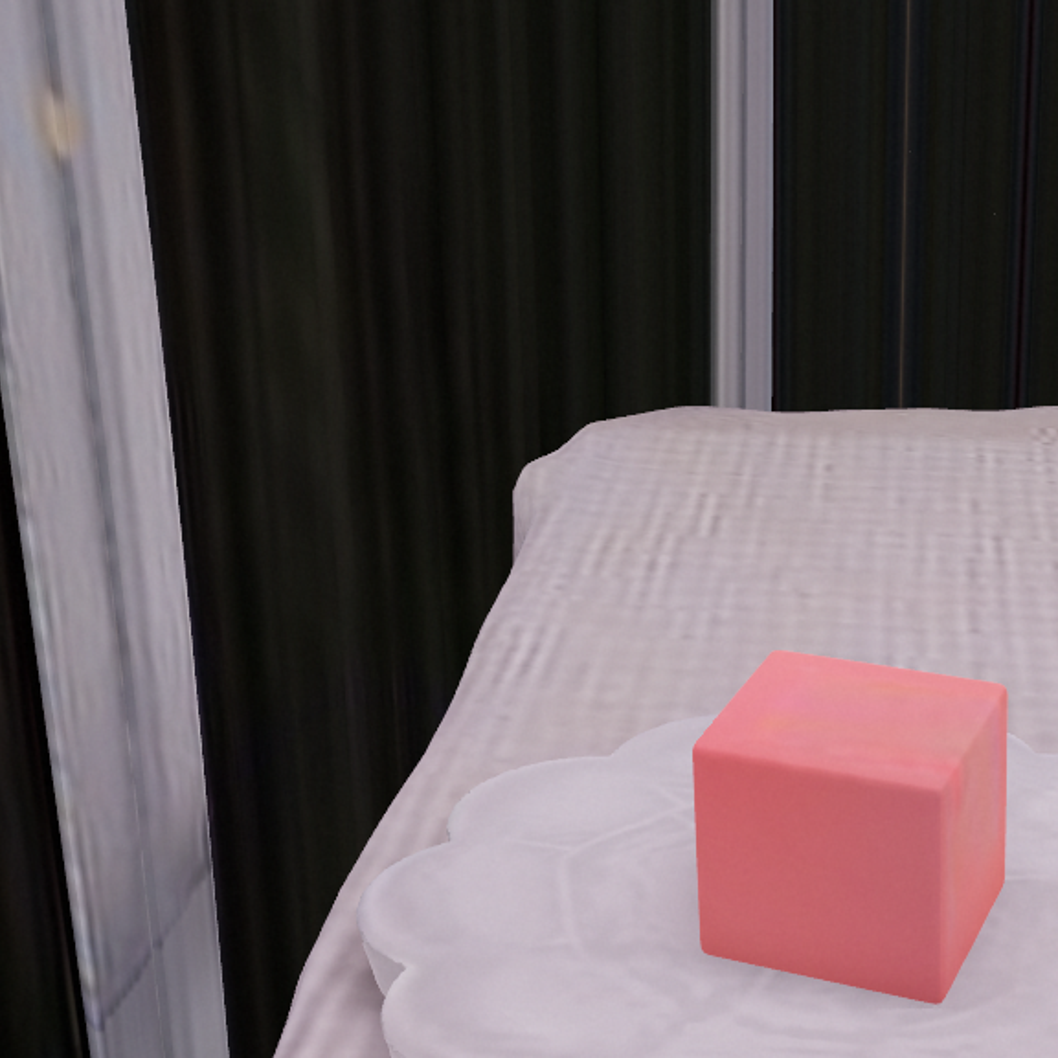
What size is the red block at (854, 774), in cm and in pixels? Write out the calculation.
Physical size ≈ 6.5 cm
Edge pixels: (823, 980), (871, 663)
Size in the image = √((871 − 823)² + (980 − 663)²) = 321 px
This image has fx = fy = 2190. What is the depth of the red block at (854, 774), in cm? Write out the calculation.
Distance = focal length × physical size ÷ size in the image = 2190 × 6.5 ÷ 321 = 44.3 cm
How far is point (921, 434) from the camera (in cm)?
79.7
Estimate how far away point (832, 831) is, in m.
0.400
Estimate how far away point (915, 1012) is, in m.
0.401
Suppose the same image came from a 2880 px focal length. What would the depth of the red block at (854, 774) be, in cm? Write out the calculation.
Distance = focal length × physical size ÷ size in the image = 2880 × 6.5 ÷ 321 = 58.3 cm
